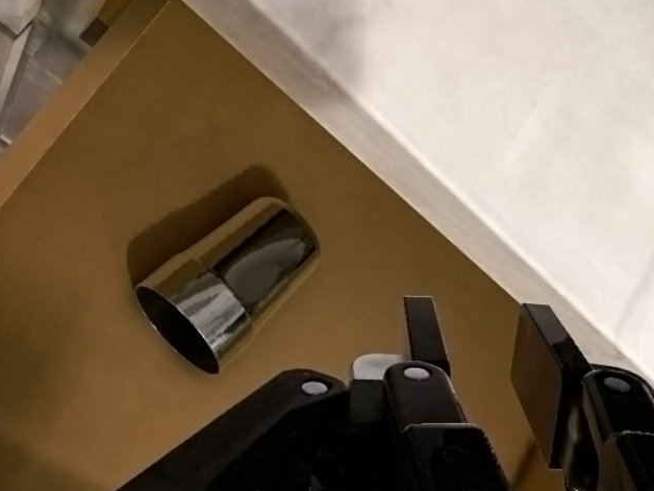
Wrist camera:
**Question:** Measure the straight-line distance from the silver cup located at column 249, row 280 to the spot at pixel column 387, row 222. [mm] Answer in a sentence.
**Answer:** The distance separating the silver cup located at column 249, row 280 and the spot at pixel column 387, row 222 is roughly 158 mm.

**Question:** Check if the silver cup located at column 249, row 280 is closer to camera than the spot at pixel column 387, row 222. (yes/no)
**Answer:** yes

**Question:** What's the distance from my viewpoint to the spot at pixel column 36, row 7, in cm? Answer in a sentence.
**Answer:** Looking through the camera, the spot at pixel column 36, row 7 is about 43.1 cm away.

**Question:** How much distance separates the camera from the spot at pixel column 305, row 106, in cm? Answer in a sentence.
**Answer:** Along the camera's viewing axis, the spot at pixel column 305, row 106 is 29.7 cm out.

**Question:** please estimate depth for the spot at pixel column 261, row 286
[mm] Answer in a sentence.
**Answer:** The distance between the lens and the spot at pixel column 261, row 286 is 398 mm.

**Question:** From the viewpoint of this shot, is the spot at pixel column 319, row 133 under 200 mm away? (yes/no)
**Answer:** no

